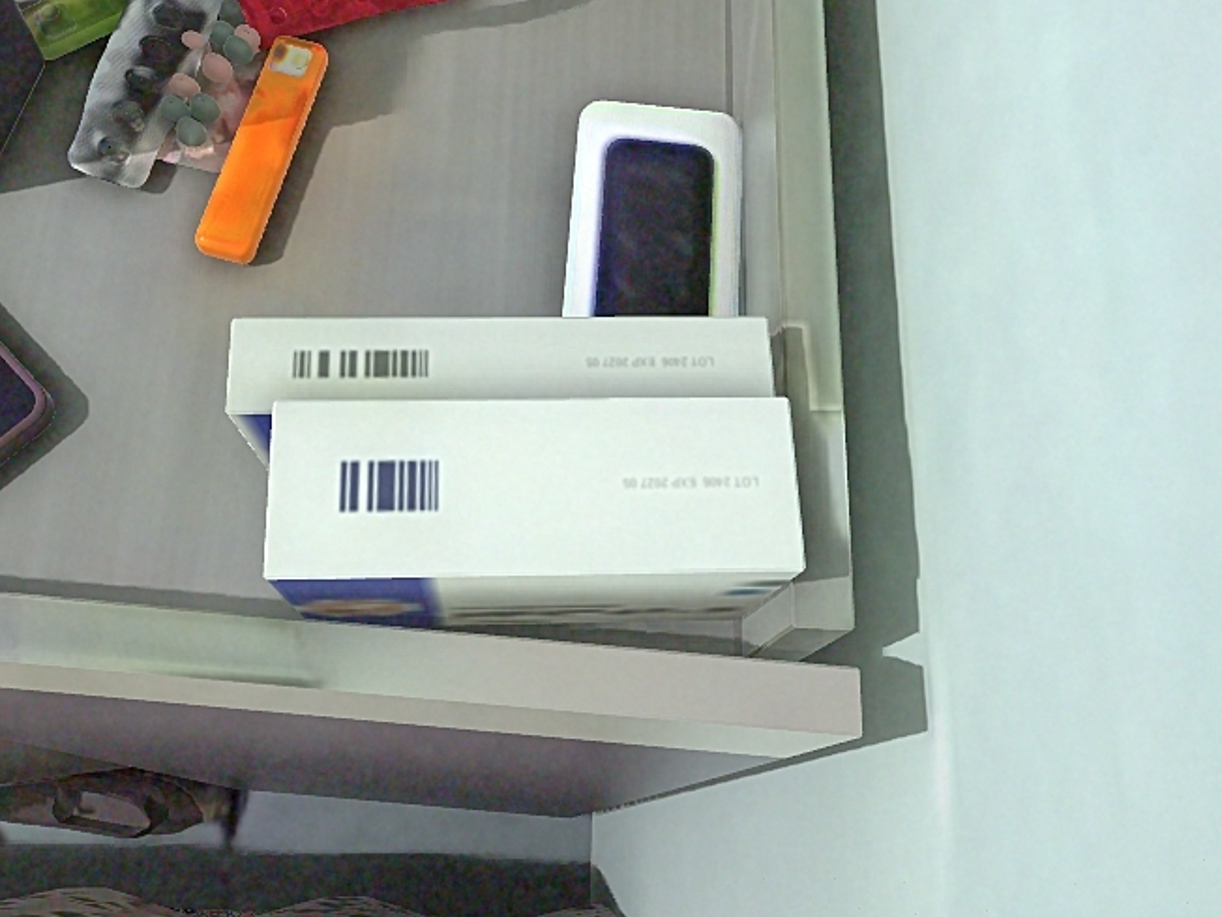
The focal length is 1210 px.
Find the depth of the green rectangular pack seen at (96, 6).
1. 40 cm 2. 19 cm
1

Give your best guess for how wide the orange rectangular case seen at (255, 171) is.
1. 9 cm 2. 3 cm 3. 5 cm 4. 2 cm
4

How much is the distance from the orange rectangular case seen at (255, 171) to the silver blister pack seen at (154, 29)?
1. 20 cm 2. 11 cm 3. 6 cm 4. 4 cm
3

